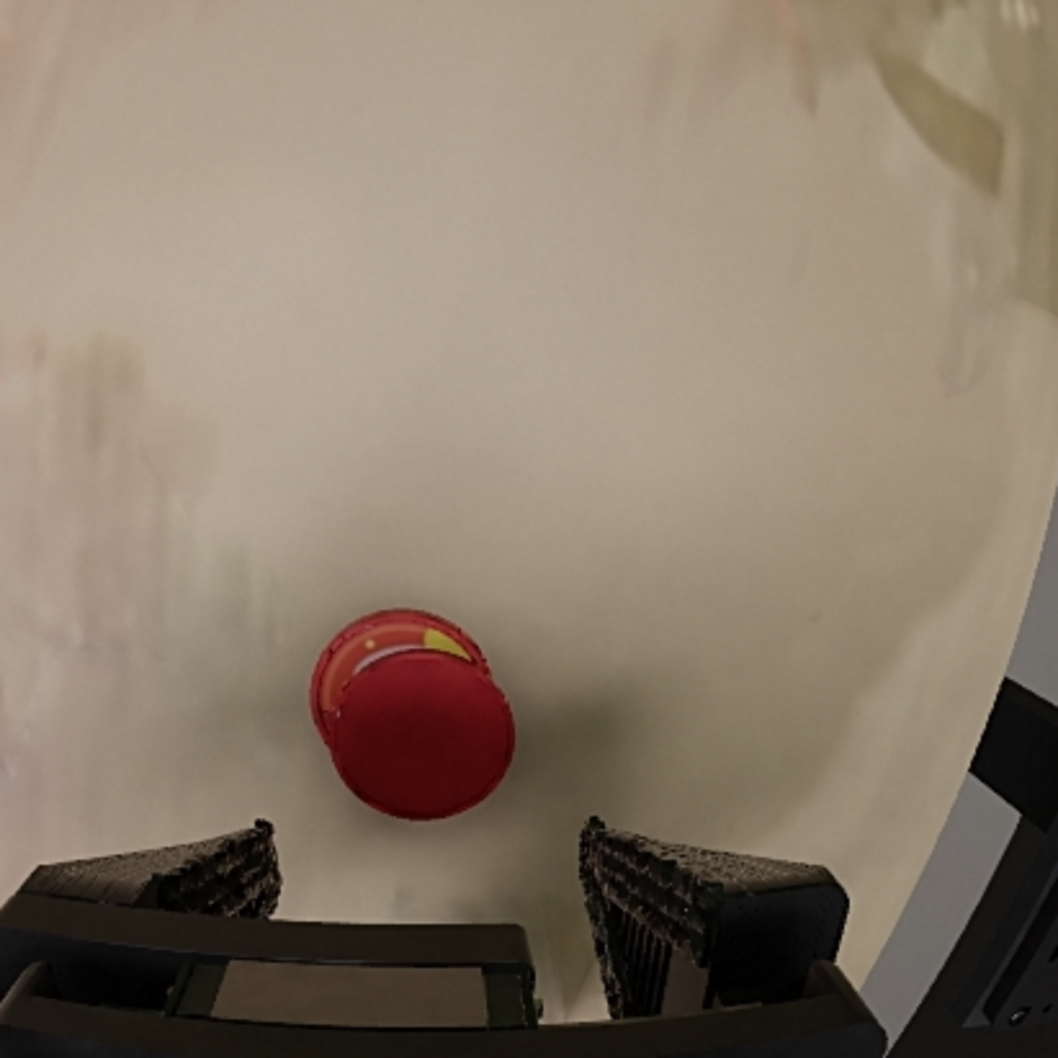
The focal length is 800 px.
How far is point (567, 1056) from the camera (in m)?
0.069
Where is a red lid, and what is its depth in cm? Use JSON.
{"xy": [462, 732], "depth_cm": 21.2}
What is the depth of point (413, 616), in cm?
20.8
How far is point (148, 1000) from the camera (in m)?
0.085
